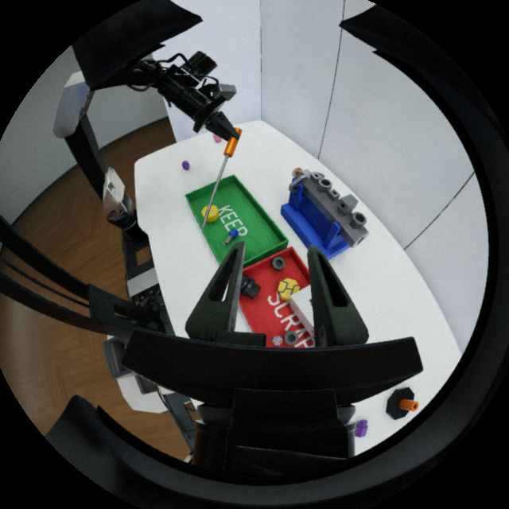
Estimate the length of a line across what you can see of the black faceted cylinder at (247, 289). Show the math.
Physical size ~ 3.6 cm
Edges: (244, 296), (253, 278)
Apparent size = sqrt((253 - 244)**2 + (296 - 278)**2) = 20 px
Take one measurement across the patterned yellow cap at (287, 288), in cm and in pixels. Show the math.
Physical size ~ 4.1 cm
Edges: (284, 300), (291, 279)
Apparent size = sqrt((291 - 284)**2 + (300 - 279)**2) = 22 px
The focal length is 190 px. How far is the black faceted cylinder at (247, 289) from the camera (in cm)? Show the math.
Depth = focal length * physical size / apparent size = 190 * 3.6 / 20 = 34.2 cm
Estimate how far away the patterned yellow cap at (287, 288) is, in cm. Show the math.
Depth = focal length * physical size / apparent size = 190 * 4.1 / 22 = 35.4 cm
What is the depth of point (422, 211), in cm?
31.2
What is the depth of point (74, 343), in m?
0.92
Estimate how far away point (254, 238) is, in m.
0.42
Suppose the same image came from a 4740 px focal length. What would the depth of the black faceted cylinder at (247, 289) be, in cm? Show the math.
Depth = focal length * physical size / apparent size = 4740 * 3.6 / 20 = 853.2 cm
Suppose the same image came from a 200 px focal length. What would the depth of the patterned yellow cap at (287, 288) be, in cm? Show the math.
Depth = focal length * physical size / apparent size = 200 * 4.1 / 22 = 37.3 cm
